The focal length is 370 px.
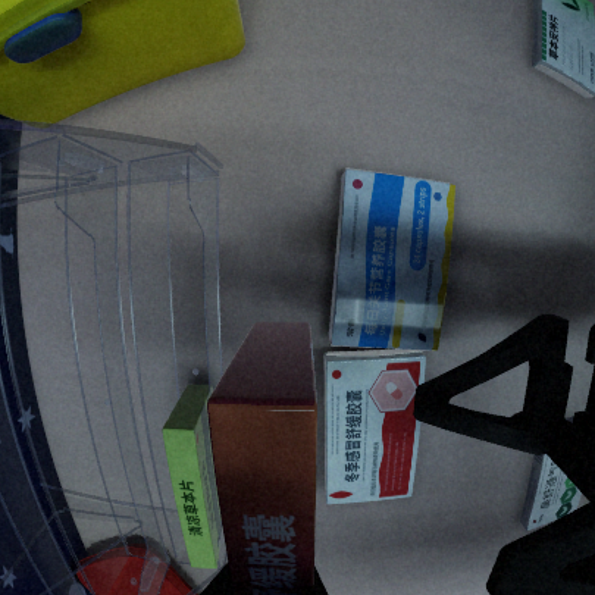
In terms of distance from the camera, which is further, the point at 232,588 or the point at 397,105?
the point at 397,105

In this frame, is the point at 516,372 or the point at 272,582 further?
the point at 516,372

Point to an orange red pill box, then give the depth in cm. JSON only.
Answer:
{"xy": [282, 394], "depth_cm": 7.0}

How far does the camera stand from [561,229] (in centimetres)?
26.9

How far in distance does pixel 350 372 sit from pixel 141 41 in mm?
270

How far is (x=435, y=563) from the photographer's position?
0.320 metres

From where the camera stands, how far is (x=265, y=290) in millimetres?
275

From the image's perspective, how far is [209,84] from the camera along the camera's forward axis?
252mm

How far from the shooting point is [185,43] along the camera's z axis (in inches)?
8.16

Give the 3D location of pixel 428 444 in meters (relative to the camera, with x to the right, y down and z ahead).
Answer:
(0.115, 0.128, 0.296)

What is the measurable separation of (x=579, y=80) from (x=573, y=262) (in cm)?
17.2

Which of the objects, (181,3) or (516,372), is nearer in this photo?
(181,3)

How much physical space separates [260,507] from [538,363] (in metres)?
0.136

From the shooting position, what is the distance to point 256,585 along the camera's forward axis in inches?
2.90

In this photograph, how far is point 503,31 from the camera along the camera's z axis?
0.242m

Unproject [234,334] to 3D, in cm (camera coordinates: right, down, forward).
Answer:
(-4.8, 2.8, 28.0)

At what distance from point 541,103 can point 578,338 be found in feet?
0.723

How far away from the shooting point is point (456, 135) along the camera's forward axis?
0.848ft
